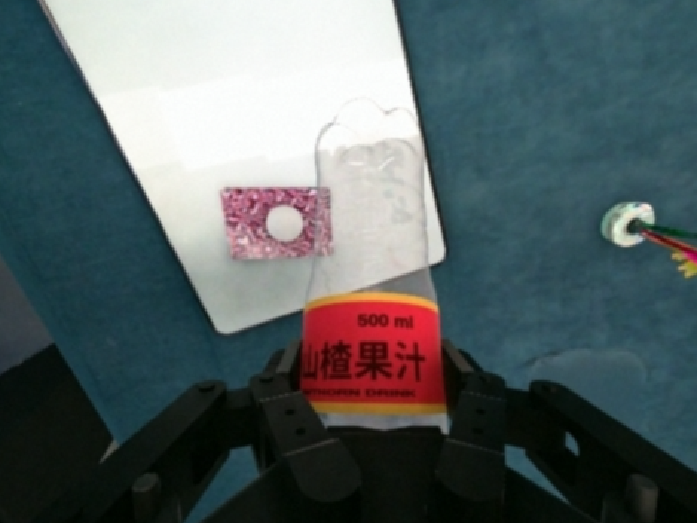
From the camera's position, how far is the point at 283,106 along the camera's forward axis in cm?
25.5

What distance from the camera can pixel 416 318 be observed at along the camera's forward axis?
0.132 metres

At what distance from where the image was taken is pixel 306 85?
0.253m

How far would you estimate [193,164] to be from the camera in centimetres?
26.2

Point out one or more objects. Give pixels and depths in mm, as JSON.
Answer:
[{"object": "clear plastic bottle", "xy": [381, 171], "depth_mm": 156}, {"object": "small white disc", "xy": [292, 226], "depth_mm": 271}]

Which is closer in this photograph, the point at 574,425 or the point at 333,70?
the point at 574,425

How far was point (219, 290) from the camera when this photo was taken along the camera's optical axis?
0.299 metres

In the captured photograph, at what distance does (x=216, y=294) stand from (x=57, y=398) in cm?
34.7

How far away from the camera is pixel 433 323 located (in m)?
0.139

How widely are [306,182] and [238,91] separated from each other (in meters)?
0.081

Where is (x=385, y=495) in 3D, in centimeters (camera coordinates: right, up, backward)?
(0.8, -4.8, -6.9)

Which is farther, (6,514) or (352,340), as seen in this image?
(6,514)

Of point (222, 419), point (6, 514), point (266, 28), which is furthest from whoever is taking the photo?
point (6, 514)

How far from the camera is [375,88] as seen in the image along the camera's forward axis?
0.848 feet

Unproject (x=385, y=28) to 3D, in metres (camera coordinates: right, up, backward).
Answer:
(0.027, 0.168, -0.246)

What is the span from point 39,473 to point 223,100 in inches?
19.48

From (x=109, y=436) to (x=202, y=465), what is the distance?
58.6cm

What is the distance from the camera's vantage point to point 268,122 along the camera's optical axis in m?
0.258
